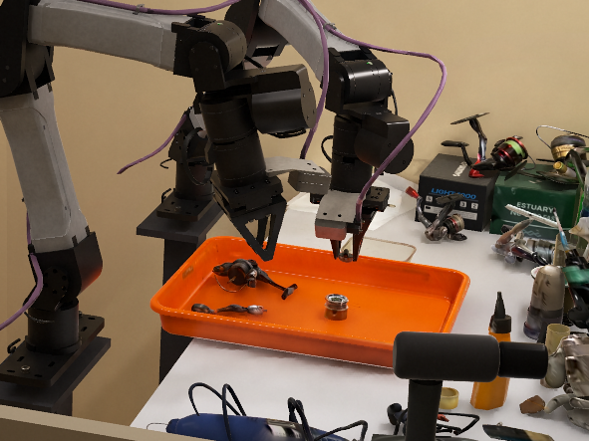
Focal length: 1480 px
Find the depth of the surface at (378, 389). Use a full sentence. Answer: Measured from the camera, the surface at (378, 389) is 6.3 feet away.
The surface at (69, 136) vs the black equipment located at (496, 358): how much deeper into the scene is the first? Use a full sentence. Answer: The camera's distance to the surface at (69, 136) is greater than its distance to the black equipment located at (496, 358) by 4.1 feet.
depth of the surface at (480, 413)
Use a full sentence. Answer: The distance from the camera to the surface at (480, 413) is 6.1 feet.
